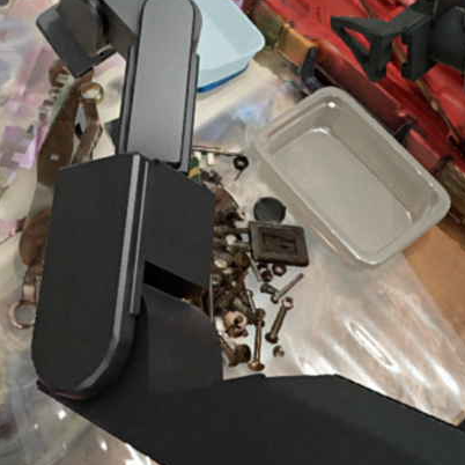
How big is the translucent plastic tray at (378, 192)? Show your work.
Actual size ~ 18.3 cm
Opposite edges: (281, 114), (410, 243)
Size in pixels = sqrt((410 - 281)**2 + (243 - 114)**2) = 182 px
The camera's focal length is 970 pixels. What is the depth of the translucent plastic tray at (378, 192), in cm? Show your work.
Distance = focal length * actual size / size in pixels = 970 * 18.3 / 182 = 97.5 cm
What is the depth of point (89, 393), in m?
0.625
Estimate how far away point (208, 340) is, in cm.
67.7
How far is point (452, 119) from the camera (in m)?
1.067
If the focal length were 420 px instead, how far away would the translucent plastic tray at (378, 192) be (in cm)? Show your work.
Distance = focal length * actual size / size in pixels = 420 * 18.3 / 182 = 42.2 cm
